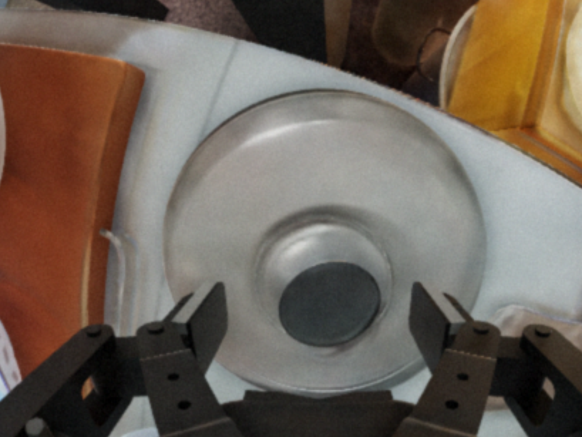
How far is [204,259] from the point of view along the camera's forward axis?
17.1 centimetres

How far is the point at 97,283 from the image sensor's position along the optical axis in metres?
0.20

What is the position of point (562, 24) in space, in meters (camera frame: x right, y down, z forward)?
(0.213, -0.157, 0.169)

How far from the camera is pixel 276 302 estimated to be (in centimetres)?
16.4

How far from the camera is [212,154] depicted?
167 millimetres

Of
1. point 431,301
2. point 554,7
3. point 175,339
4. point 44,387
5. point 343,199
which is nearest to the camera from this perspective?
point 44,387

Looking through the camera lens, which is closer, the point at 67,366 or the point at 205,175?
the point at 67,366

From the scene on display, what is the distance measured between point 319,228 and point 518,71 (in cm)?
26.4

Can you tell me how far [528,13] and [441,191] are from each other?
0.27 meters

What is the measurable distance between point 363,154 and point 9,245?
0.851 ft

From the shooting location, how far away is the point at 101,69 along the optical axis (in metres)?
0.16

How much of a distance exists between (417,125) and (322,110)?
0.162 ft

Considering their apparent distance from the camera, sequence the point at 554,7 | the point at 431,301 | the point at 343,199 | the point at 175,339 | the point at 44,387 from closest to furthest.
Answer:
the point at 44,387, the point at 175,339, the point at 431,301, the point at 343,199, the point at 554,7

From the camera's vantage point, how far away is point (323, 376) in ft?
0.59

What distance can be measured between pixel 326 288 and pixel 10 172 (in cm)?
23.1

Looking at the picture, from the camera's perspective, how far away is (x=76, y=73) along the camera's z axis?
0.530 ft

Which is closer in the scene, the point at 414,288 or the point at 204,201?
the point at 414,288

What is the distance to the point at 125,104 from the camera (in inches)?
6.71

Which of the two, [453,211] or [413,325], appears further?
[453,211]

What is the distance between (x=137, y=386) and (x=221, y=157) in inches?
4.58

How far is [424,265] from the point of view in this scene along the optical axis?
159mm

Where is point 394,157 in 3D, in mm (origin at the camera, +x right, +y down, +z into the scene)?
(50, -30, 153)

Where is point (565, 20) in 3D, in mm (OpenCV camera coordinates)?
(217, -162, 168)
